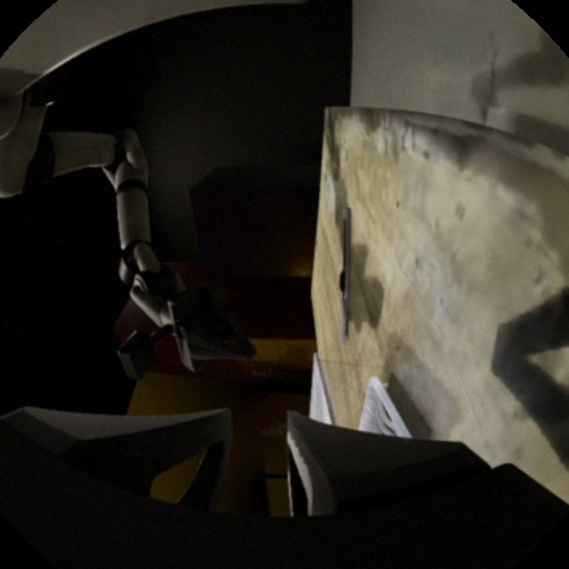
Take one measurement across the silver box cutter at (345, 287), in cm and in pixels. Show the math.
Real size ≈ 18.8 cm
Edges: (345, 208), (345, 335)
Size in pixels = 335 - 208 = 127 px
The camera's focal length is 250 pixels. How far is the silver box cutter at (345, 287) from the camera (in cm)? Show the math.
Distance from the camera = focal length × real size / size in pixels = 250 × 18.8 / 127 = 37.0 cm
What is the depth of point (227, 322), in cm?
29.6
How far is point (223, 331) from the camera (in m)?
0.300
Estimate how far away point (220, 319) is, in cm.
29.1
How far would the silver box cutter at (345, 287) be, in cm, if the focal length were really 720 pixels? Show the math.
Distance from the camera = focal length × real size / size in pixels = 720 × 18.8 / 127 = 106.6 cm
